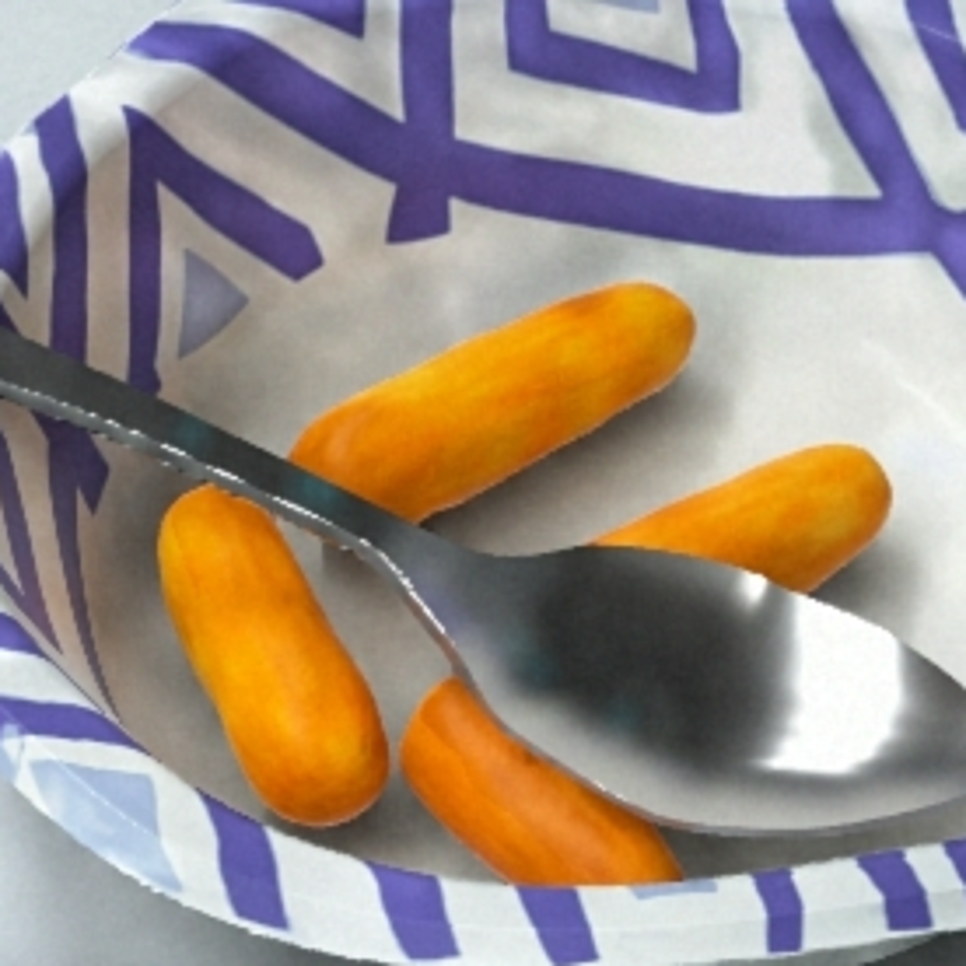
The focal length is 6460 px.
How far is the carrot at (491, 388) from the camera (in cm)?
64.6
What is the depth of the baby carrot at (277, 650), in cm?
62.8
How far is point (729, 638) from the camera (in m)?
0.645
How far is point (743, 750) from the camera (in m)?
0.638
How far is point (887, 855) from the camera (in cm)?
59.5
